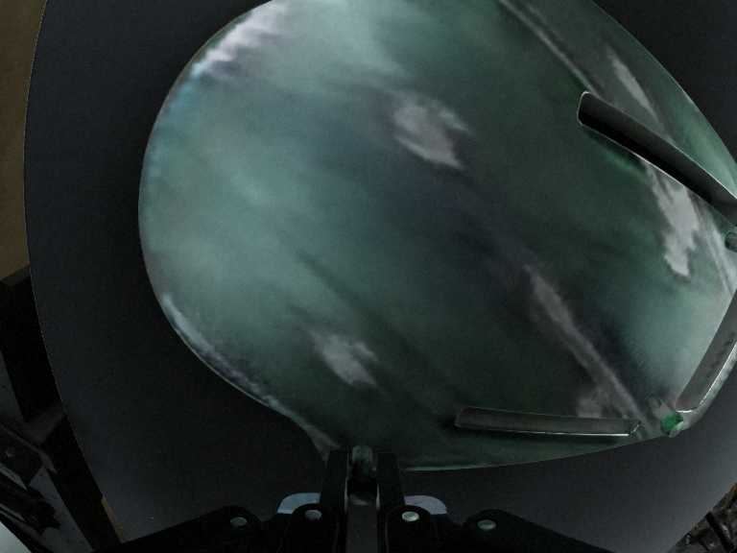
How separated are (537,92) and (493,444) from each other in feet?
0.41

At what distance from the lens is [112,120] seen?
98 millimetres

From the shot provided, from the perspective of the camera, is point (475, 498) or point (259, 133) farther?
point (475, 498)

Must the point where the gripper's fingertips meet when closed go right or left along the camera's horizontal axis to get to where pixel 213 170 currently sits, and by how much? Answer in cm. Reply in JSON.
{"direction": "left", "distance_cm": 3.9}

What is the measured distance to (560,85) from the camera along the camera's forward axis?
7.9cm

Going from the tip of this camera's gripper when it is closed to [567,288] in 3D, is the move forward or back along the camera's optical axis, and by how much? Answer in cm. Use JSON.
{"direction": "back", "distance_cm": 1.7}

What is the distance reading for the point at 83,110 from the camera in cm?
9.5

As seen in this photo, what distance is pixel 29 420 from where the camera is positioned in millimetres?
137

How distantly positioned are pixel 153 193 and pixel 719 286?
0.21m

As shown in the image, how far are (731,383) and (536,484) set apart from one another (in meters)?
0.17

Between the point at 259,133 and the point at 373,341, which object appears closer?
the point at 259,133

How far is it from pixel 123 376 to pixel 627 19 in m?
0.26

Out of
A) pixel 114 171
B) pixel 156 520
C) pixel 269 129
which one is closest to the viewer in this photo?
pixel 269 129

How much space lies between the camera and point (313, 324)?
0.10 metres

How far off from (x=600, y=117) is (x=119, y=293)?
0.19 metres

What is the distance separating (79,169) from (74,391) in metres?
0.12

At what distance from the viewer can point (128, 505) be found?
18.5 centimetres

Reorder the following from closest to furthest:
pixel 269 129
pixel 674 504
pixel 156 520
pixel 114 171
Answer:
1. pixel 269 129
2. pixel 114 171
3. pixel 156 520
4. pixel 674 504

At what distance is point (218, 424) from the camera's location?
5.79 inches

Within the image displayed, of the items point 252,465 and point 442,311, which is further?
point 252,465

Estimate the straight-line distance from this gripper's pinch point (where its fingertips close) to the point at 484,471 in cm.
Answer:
8.1

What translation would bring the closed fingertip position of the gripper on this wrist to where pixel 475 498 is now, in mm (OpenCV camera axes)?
(63, 53, 53)

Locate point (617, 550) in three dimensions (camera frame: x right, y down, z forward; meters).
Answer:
(0.269, 0.296, 0.242)

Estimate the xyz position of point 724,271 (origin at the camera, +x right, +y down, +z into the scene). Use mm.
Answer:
(151, -2, 100)

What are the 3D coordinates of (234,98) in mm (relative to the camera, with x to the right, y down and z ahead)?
(-34, -46, 80)

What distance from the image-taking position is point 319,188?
3.53 inches

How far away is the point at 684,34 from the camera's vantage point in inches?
3.26
